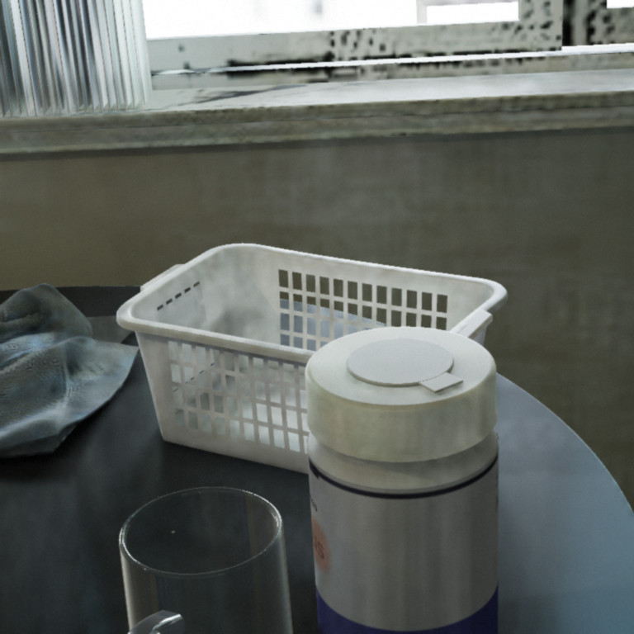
In camera coordinates, the white plastic basket near (219, 409) has a depth of 1.12 m.
In camera coordinates, the white canister near (372, 484) has a depth of 0.68 m.
In camera coordinates, the spot at (499, 185) has a depth of 1.64 m.
In camera coordinates, the spot at (598, 114) has a depth of 1.59 m.
In camera coordinates, the spot at (442, 320) has a depth of 1.72 m.
In camera coordinates, the spot at (630, 114) has a depth of 1.59 m.
The spot at (337, 489) lies at roughly 0.69 m from the camera.
